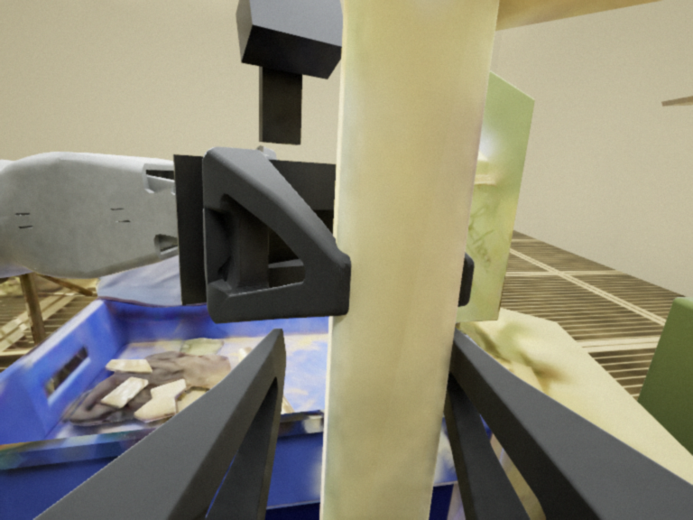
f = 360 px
Let me know the depth of pixel x=355, y=121. Report lengths in centimetres. Answer: 7.9
Please report the distance between the lens and pixel x=177, y=469. Report lengths in centimetres. Answer: 5.5
I'd like the distance from the camera to pixel x=151, y=287. Report lengths in centimetres. Answer: 68.3
What depth would a depth sensor at the camera report for pixel x=443, y=38 in centimetres? Answer: 7.6
Depth reading at pixel x=260, y=390 in centimetres? Answer: 8.7
